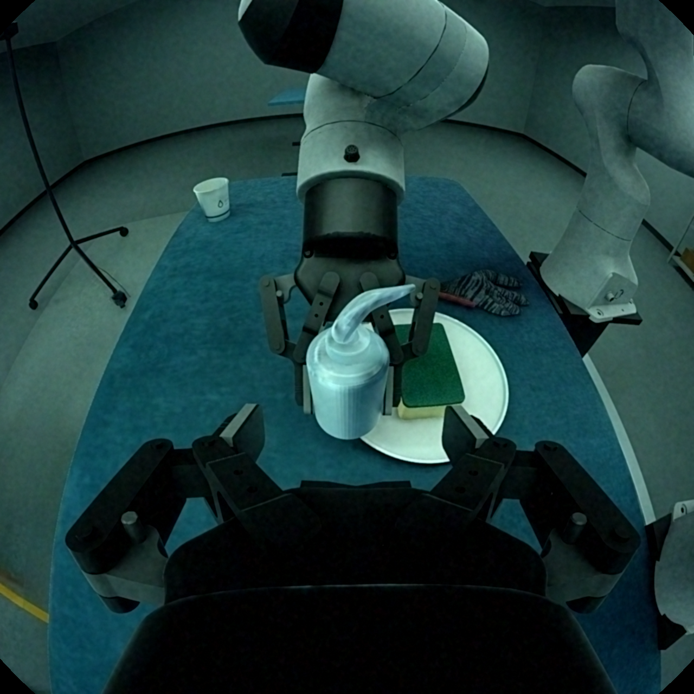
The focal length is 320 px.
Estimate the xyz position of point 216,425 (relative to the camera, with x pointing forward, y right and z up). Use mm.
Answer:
(315, -138, -83)

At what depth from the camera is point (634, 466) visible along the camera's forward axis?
0.754 m

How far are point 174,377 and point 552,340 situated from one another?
0.510 m

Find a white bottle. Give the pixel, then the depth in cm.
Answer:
(352, 393), 19.3 cm

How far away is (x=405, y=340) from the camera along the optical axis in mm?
345

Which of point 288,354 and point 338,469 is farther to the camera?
point 338,469

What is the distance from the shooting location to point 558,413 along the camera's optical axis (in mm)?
324

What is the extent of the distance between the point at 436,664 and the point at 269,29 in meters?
0.224

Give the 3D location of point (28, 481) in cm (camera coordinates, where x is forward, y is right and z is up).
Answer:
(81.6, -138.9, -58.5)

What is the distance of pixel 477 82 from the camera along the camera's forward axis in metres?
0.154

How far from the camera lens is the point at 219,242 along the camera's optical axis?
54.3cm

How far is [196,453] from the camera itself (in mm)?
92

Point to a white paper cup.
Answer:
[213,199]

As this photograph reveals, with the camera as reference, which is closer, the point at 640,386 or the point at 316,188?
the point at 316,188

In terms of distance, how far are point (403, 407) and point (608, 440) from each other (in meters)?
0.277

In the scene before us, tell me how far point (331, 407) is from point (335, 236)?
11.4 centimetres

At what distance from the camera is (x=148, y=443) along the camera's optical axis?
0.094m

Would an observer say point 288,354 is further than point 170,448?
Yes

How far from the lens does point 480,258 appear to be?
1.698ft
